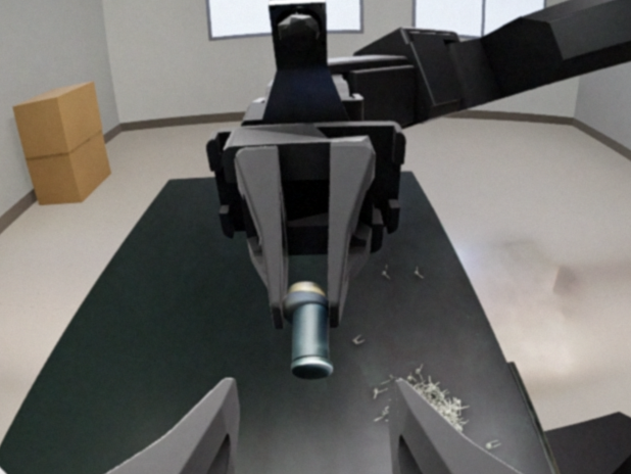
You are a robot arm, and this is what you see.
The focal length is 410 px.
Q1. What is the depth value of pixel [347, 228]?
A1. The camera is separated from pixel [347, 228] by 15.8 cm.

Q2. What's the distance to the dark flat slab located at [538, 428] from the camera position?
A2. The dark flat slab located at [538, 428] appears at a camera distance of 35.3 cm.

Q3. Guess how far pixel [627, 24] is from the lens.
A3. Pixel [627, 24] has a depth from the camera of 28.9 cm.

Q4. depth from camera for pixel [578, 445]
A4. Along the camera's viewing axis, pixel [578, 445] is 73.7 cm out.

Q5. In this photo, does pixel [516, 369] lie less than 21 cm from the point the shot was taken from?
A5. No.

